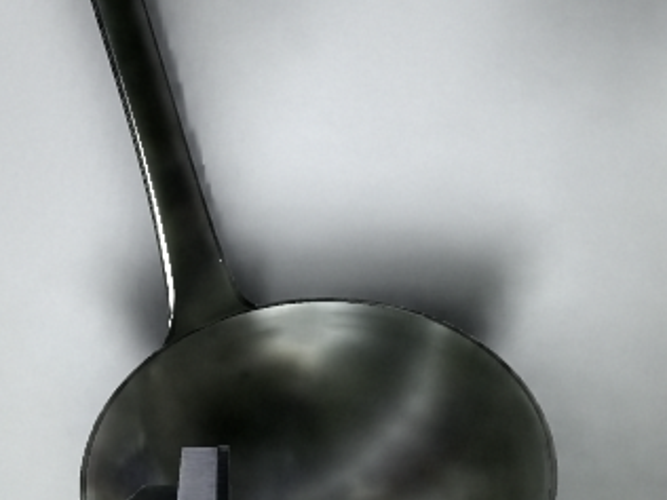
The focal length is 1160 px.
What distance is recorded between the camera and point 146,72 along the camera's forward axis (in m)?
0.23

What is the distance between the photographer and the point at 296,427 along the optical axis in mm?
258

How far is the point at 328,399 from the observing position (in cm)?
25.9

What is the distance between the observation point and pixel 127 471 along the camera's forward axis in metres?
0.23

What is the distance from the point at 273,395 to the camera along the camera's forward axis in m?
0.26

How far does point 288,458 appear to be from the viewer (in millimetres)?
256

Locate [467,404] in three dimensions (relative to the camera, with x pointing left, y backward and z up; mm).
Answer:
(-28, -245, -33)

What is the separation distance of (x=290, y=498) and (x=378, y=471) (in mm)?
20

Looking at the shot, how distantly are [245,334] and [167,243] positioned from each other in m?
0.03

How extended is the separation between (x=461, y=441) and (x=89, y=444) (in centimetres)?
7.8

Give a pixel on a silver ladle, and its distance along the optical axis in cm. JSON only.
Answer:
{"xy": [385, 463], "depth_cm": 25.3}

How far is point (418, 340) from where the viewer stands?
0.25 m

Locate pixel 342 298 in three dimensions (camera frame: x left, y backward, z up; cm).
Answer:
(-0.2, -25.3, -1.1)

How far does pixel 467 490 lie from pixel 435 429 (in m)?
0.02

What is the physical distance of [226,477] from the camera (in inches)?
5.70
